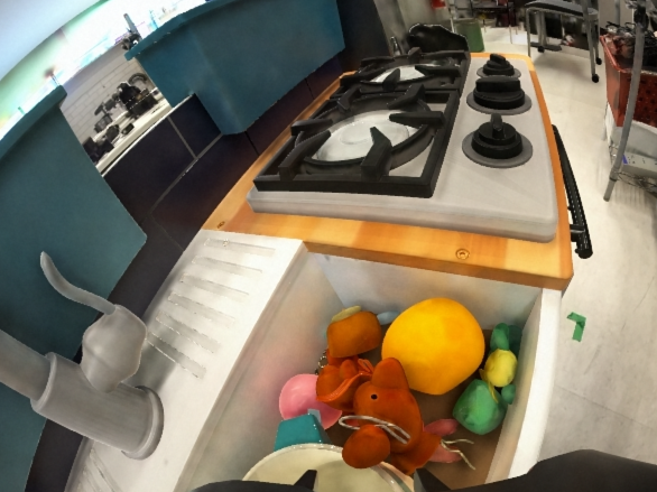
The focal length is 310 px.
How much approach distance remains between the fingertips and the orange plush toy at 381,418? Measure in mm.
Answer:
35
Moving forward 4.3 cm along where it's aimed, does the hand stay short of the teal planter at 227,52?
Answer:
Yes
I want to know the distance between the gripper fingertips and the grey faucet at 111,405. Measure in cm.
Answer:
14
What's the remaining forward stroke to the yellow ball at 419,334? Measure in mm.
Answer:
58
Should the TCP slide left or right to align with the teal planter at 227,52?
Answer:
left
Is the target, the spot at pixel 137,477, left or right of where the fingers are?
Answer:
left
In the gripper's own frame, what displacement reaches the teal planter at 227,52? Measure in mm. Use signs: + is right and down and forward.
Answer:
[-105, -255, 93]
